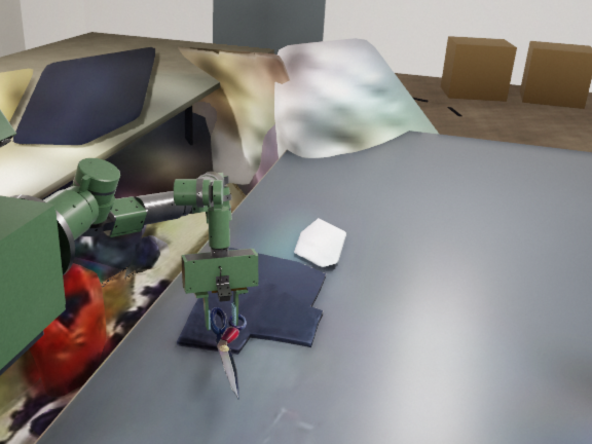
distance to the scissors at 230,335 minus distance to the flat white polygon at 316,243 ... -0.6 metres
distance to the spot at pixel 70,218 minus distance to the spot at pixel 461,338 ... -0.4 metres
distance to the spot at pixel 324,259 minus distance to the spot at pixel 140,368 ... 0.5 metres
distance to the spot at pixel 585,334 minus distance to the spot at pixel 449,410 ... 0.3 metres
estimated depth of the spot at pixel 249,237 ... 2.0 metres
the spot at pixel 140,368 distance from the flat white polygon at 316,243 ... 0.7 metres
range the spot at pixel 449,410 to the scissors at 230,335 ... 0.5 metres
